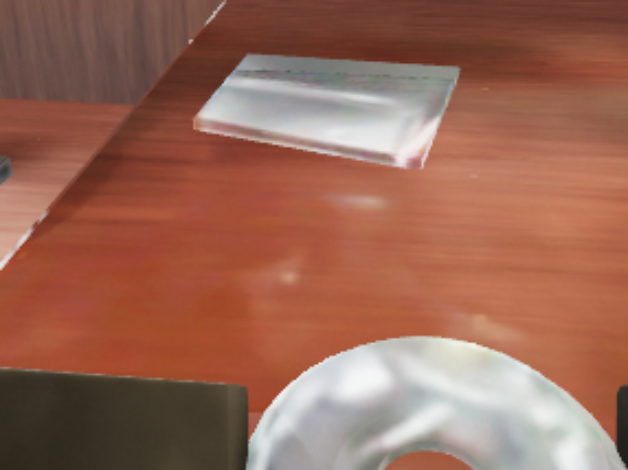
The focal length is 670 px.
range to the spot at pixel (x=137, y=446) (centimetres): 4.4
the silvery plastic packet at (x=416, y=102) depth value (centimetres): 23.8
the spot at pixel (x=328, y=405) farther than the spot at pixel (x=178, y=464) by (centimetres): 3.9
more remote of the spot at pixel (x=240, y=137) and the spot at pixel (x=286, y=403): spot at pixel (x=240, y=137)
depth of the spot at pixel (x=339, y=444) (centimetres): 9.2
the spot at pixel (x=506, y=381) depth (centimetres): 9.4
